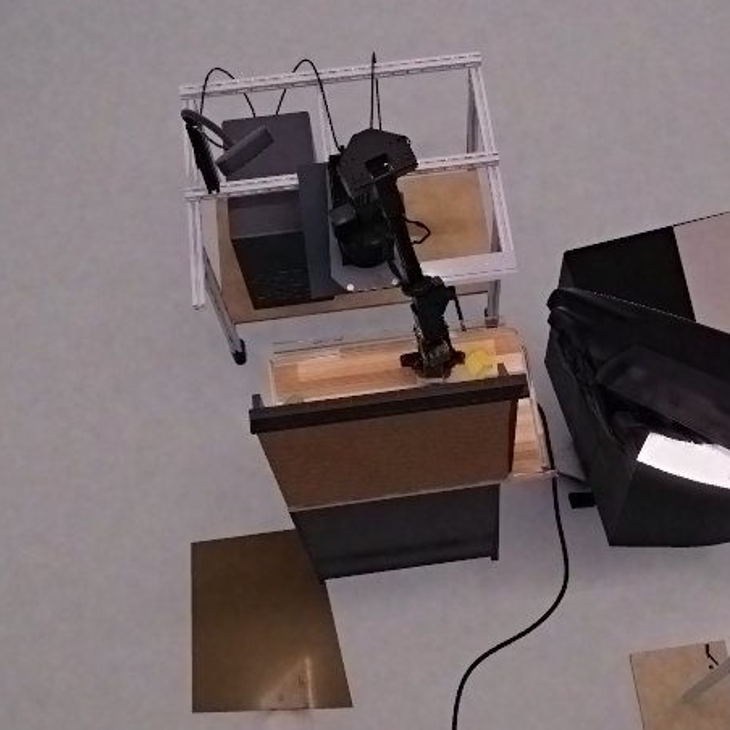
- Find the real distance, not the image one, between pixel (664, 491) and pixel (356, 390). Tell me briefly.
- Straight-line distance, pixel (664, 491) to pixel (356, 390): 1.9 feet.
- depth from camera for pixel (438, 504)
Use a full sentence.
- In this image, the depth of pixel (438, 504) is roughly 6.7 feet.
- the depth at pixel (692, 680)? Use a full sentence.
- From the viewpoint of this photo, pixel (692, 680) is 7.6 feet away.
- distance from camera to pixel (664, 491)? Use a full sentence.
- Pixel (664, 491) lies at roughly 7.0 feet from the camera.
